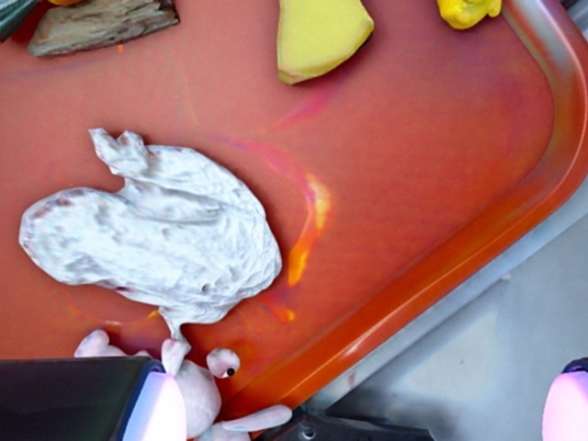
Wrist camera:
Question: Guess how far the point at column 527, row 377 is from the lens.
Answer: 323 millimeters

Question: What depth does the camera see the point at column 416, row 254 at?
Answer: 300 millimeters

Question: Say the depth of the point at column 520, row 50.
Answer: 282 millimeters

Question: The point at column 155, row 224 is how far from the camera?
Answer: 281 millimeters

Question: camera to the point at column 254, row 14 distance pls
Answer: 282 millimeters

Question: distance the point at column 527, row 377 and the point at column 520, row 50
Answer: 172 millimeters

Question: What is the distance between the camera and the point at column 94, row 329?
Answer: 311 millimeters

Question: The point at column 552, row 299 — depth?
Answer: 315 millimeters

